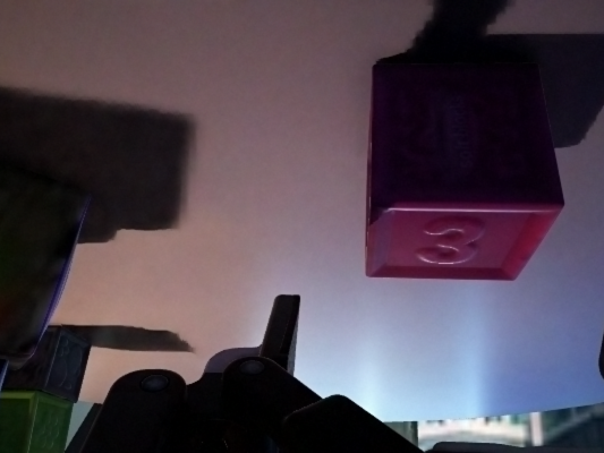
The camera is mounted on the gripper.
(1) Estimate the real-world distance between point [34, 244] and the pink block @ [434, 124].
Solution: 178 mm.
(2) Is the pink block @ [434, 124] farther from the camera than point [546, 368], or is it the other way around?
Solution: Point [546, 368].
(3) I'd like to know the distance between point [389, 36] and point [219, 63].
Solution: 57 mm.
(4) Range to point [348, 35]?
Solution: 170 mm.
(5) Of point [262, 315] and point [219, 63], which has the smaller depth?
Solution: Point [219, 63].
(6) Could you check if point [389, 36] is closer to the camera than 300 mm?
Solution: Yes.
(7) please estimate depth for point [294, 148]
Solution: 225 mm.
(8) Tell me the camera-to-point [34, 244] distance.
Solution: 241 mm.
